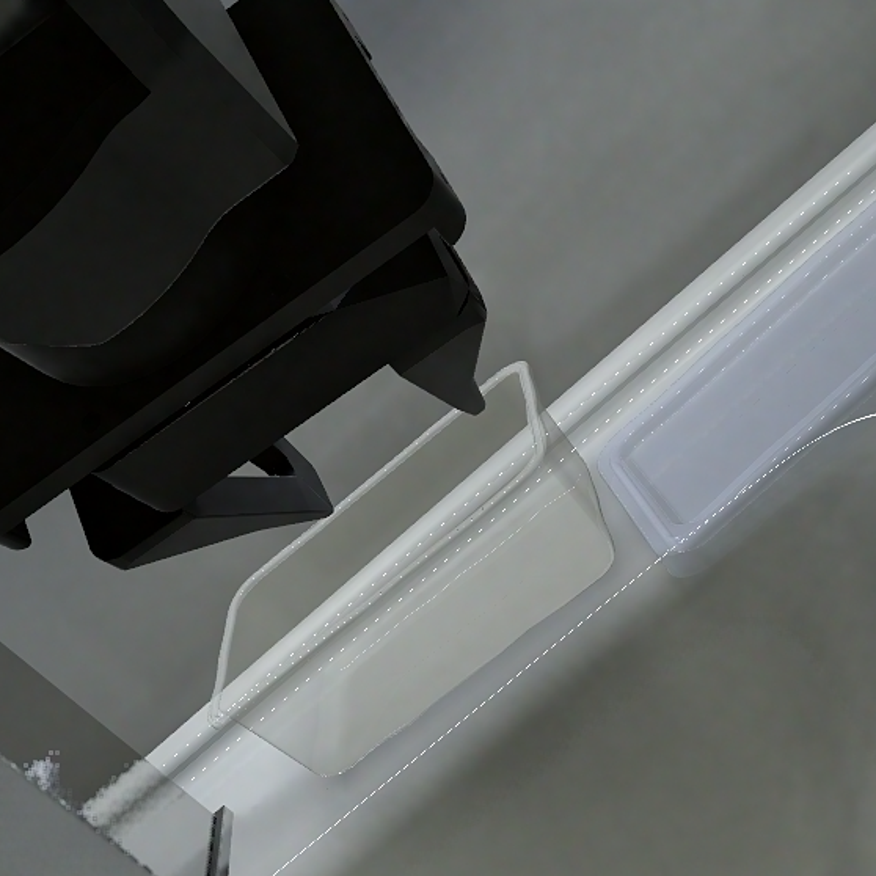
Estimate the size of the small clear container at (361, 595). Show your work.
Actual size ≈ 12.9 cm
Edge pixels: (243, 726), (577, 451)
Size in pixels = √((577 - 243)² + (726 - 451)²) = 433 px
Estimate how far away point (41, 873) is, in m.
0.429
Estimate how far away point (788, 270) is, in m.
0.482
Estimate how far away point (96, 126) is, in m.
0.197
